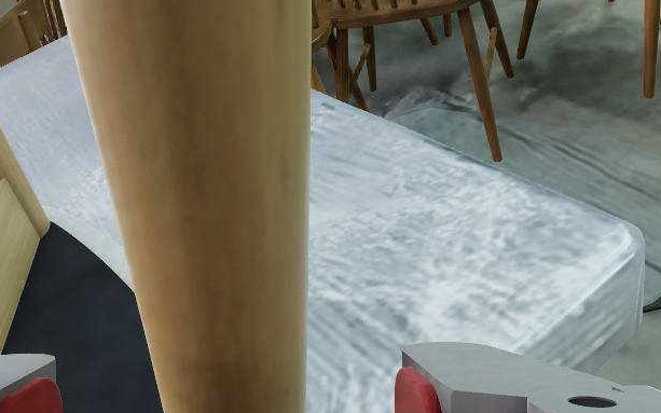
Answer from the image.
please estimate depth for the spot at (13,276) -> 18.3 inches
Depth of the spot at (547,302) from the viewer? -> 17.2 inches
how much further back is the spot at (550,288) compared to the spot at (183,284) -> 12.9 inches
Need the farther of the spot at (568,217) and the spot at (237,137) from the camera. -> the spot at (568,217)
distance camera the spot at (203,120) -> 3.7 inches
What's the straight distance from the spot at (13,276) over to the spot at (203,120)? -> 17.0 inches
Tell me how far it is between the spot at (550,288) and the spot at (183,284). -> 14.6 inches
